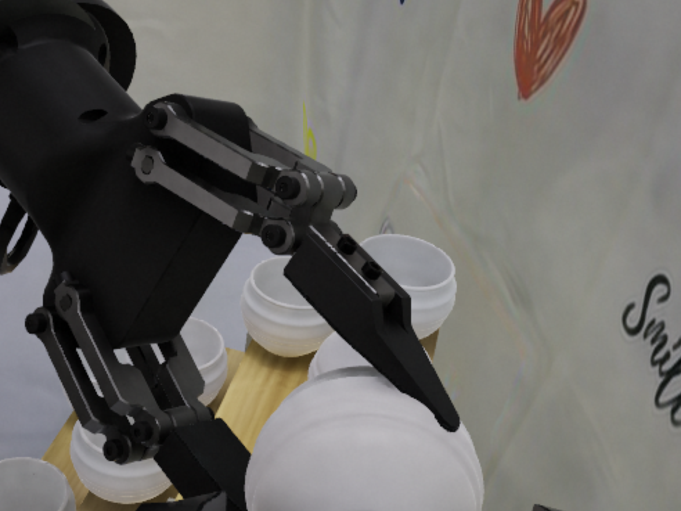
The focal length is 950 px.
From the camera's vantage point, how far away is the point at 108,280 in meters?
0.284

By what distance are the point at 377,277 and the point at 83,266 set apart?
9.8cm

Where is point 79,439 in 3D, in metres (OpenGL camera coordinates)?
(-0.133, -0.094, -0.487)

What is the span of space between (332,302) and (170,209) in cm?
5.9

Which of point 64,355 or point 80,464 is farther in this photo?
point 80,464

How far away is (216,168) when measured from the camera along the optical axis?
0.268m

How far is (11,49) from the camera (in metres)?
0.298

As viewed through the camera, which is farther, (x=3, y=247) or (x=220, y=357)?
(x=220, y=357)

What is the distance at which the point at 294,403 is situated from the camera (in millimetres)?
239

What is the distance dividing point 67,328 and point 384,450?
12.1 centimetres

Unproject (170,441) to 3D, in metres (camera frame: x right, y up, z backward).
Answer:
(-0.049, -0.053, -0.273)

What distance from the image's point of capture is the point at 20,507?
539 mm

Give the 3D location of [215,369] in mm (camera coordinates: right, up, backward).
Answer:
(-73, -66, -552)

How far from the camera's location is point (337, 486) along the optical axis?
218mm

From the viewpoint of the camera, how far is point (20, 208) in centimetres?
31.8

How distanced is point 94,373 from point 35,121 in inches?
3.05

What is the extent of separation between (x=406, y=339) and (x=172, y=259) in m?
0.072

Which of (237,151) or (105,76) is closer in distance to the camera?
(237,151)

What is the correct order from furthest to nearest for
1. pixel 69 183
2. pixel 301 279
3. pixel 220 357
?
pixel 220 357 > pixel 69 183 > pixel 301 279

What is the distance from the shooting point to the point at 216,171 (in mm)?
268

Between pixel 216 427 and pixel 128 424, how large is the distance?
0.089 ft

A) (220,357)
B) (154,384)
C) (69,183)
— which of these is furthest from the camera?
(220,357)

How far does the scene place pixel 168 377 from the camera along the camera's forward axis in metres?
0.295
